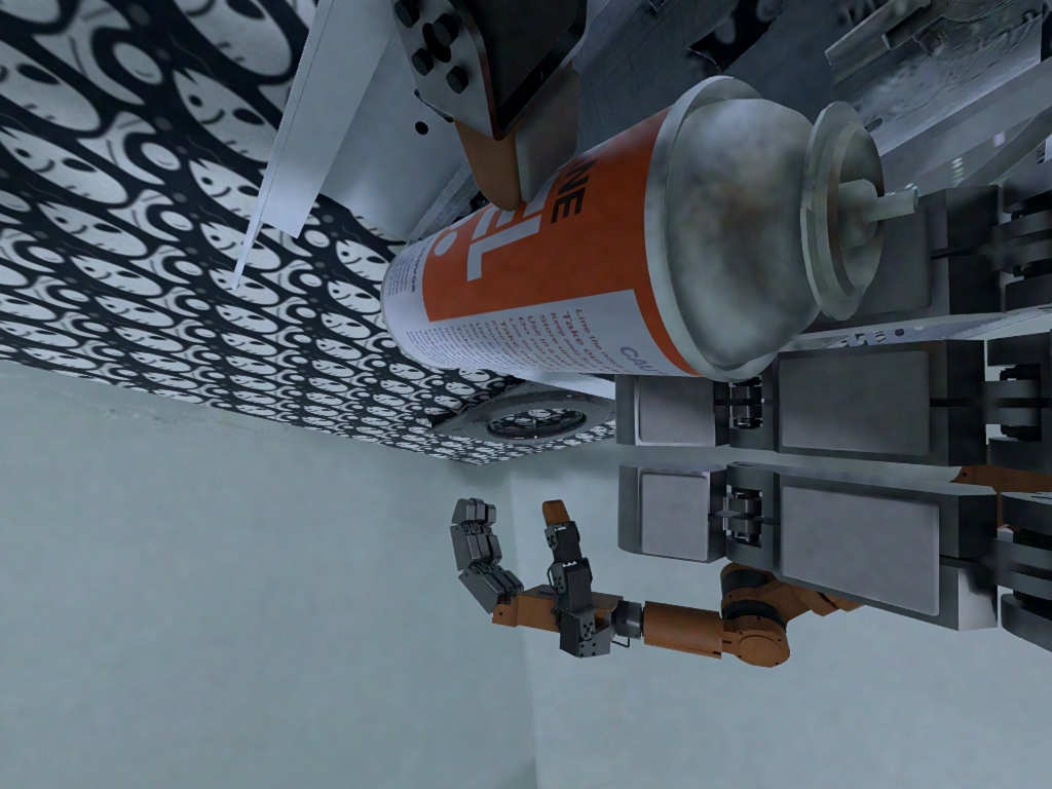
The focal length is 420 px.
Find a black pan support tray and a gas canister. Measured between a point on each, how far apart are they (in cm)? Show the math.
Black pan support tray: at (472, 421), depth ≈ 50.1 cm
Gas canister: at (752, 238), depth ≈ 7.5 cm
Gap in the image plane ≈ 12.2 cm
Depth gap = 50.1 - 7.5 = 42.6 cm
Total distance = √(gap in the image plane² + depth gap²) = √(12.2² + 42.6²) = 44.3 cm
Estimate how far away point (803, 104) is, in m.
0.18
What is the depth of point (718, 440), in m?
0.14
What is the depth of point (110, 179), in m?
0.20
